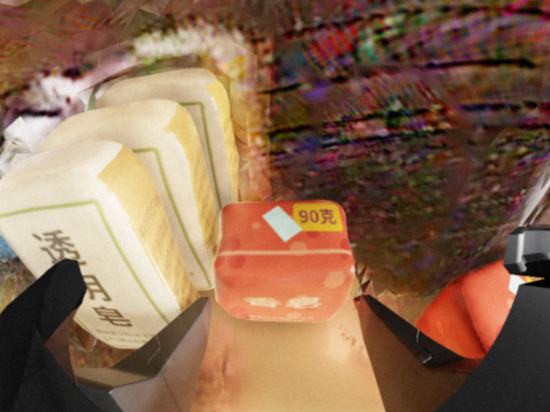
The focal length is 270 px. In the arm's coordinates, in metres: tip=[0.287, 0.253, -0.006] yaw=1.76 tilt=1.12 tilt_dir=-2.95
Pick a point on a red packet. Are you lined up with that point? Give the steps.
Red packet: at (305, 242)
Going straight down, the gripper lands at: (282, 335)
Error right in the picture ≈ 0.009 m
Error up in the picture ≈ 0.024 m
Picture right, in the arm's axes = (cos(yaw), sin(yaw)) = (cos(1.76), sin(1.76)) = (-0.188, 0.982)
Picture up, in the arm's axes = (-sin(yaw), cos(yaw)) = (-0.982, -0.188)
Move = error right · picture right + error up · picture up = 0.009 · (-0.188, 0.982) + 0.024 · (-0.982, -0.188) = (-0.025, 0.004) m
Target = tip + move = (0.287, 0.253) + (-0.025, 0.004) = (0.262, 0.257) m
Length of the move = √((-0.025)² + 0.004²) = 0.025 m
Lined up (within 0.02 m)? 0.025 ≥ 0.02, so no
